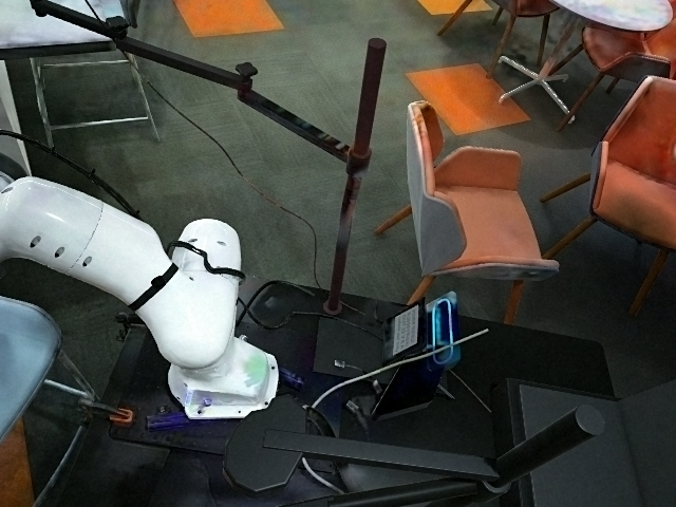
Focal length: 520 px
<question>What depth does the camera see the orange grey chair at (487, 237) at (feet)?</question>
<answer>6.6</answer>
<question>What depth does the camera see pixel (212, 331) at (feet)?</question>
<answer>2.4</answer>
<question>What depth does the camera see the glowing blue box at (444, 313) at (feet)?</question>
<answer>4.3</answer>
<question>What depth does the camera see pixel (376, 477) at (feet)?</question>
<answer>3.6</answer>
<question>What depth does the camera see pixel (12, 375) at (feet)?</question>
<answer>4.1</answer>
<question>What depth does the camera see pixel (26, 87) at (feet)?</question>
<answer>8.7</answer>
